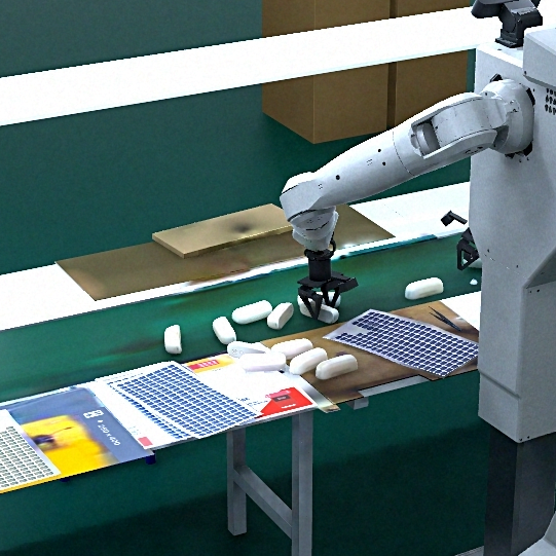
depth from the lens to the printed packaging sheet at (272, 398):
13.5 feet
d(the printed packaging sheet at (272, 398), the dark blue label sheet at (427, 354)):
1.4 feet
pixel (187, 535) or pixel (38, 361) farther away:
Pixel (187, 535)
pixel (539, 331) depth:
13.0 feet
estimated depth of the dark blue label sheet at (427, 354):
14.2 feet
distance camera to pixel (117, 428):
13.1 feet
